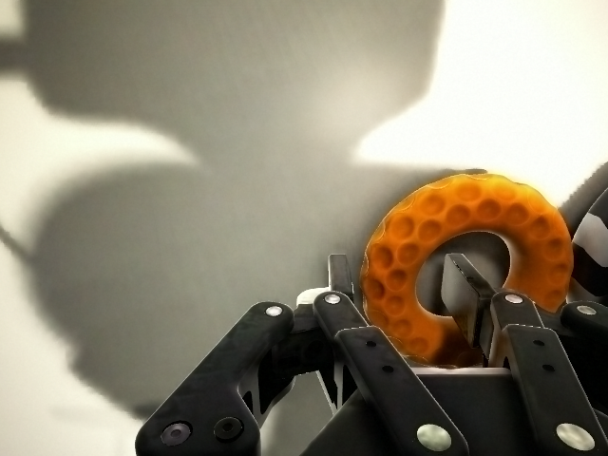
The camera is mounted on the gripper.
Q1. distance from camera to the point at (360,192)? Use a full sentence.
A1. The z-distance from the camera to the point at (360,192) is 166 mm.

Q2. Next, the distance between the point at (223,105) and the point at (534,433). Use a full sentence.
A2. The distance separating the point at (223,105) and the point at (534,433) is roughly 136 mm.

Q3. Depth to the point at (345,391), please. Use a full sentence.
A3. The camera sees the point at (345,391) at a depth of 102 mm.

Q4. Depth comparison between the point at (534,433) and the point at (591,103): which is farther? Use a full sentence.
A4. Looking at the point at (534,433) and the point at (591,103), the one further back is the point at (591,103).

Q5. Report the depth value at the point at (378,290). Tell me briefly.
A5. The point at (378,290) sits 160 mm from the camera.

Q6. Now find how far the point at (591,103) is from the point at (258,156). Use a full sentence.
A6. distance from the point at (258,156) to the point at (591,103) is roughly 134 mm

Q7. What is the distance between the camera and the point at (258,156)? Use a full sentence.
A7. The point at (258,156) has a depth from the camera of 159 mm.

